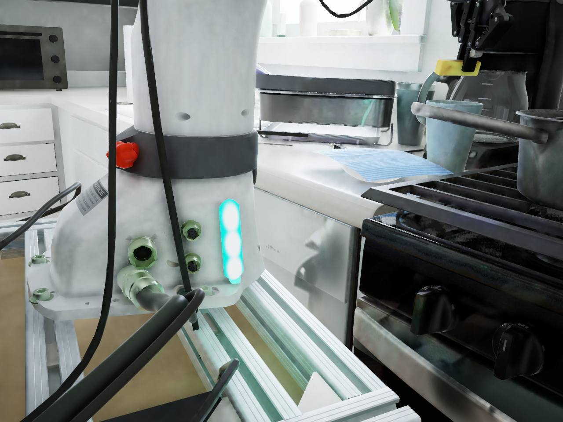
Q: Q: distance between the black stovetop at (x=492, y=190) and pixel (x=442, y=18)?
A. 792 mm B. 1242 mm
A: A.
Q: what's the real distance the blue fabric at (x=392, y=168) to the dish rack at (x=278, y=108)
A. 1162 mm B. 727 mm C. 455 mm
A: C.
Q: Estimate how far from the lens the blue fabric at (x=392, y=168) is.
A. 342 mm B. 749 mm C. 156 mm D. 71 mm
A: B.
Q: How far from pixel (x=43, y=358) is the large silver pot at (x=534, y=139)?
A. 524 mm B. 164 mm C. 293 mm
A: A.
